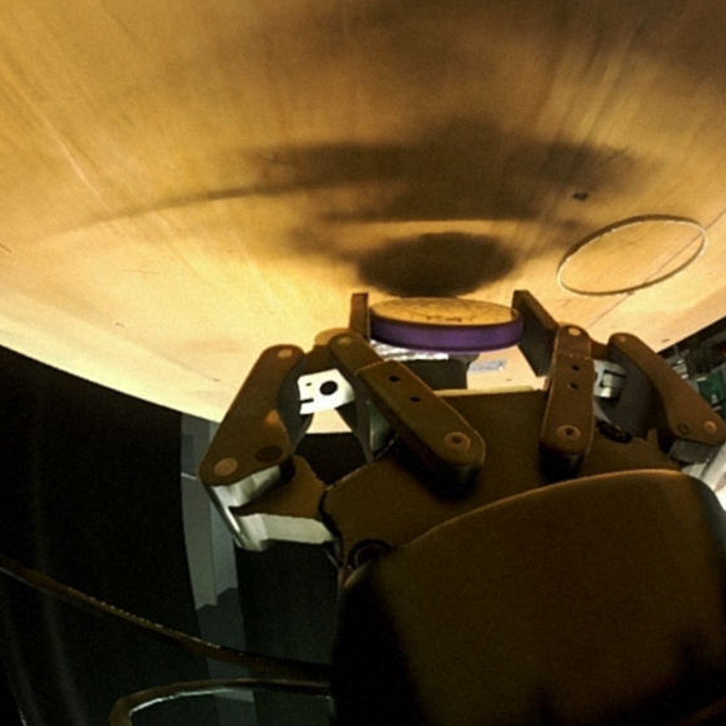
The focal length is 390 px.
In this picture, how far from the camera is the jar lid at pixel 498,325? [centimeters] approx. 13.1 centimetres
What distance separates the surface at 518,191 from the camera? [centimeters] approx. 11.1 centimetres
From where the camera stands, is the surface at 722,439 or the surface at 353,631 closer? the surface at 353,631
